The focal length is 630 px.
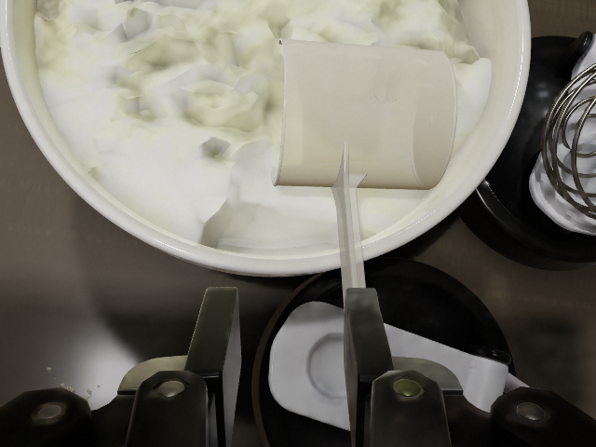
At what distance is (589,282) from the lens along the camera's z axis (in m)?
0.258

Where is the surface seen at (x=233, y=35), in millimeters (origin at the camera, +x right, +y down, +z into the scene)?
(-20, -59, 196)

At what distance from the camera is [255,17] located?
195 millimetres

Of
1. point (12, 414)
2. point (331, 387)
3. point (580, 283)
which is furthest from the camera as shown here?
point (580, 283)

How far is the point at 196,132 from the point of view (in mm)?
196

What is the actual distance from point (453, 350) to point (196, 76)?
11.9 centimetres

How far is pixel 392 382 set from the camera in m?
0.105

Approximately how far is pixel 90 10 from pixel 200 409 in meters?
0.150

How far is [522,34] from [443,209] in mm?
65

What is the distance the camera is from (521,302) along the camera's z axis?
0.253 metres

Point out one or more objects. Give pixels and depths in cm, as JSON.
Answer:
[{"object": "white bowl", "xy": [15, 46], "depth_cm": 18.2}, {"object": "silver wire ball", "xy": [573, 95], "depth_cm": 18.4}, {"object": "translucent scoop", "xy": [403, 108], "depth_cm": 17.6}]

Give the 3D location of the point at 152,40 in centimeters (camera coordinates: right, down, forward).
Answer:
(-4.6, -5.8, 19.8)

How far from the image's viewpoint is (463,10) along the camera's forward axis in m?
0.231

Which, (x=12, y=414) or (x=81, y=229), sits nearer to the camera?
(x=12, y=414)

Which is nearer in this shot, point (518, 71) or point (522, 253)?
point (518, 71)

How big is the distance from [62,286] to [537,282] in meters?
0.188

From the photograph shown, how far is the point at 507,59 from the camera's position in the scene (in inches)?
7.98

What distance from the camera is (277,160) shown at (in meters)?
0.211
